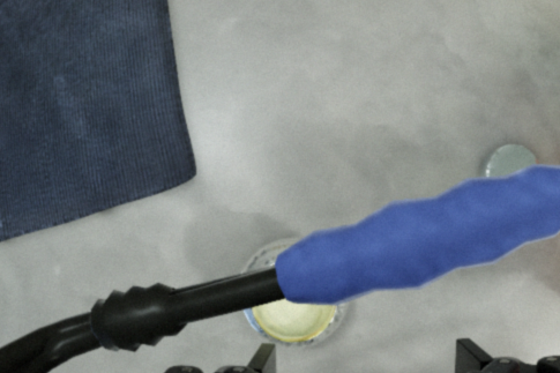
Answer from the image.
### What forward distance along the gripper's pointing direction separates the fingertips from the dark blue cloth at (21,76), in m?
roughly 0.087 metres

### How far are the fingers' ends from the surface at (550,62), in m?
roughly 0.351 metres

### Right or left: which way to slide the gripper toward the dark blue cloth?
left

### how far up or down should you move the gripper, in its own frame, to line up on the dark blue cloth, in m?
up 0.206 metres

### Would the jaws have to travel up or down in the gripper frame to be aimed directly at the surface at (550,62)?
up

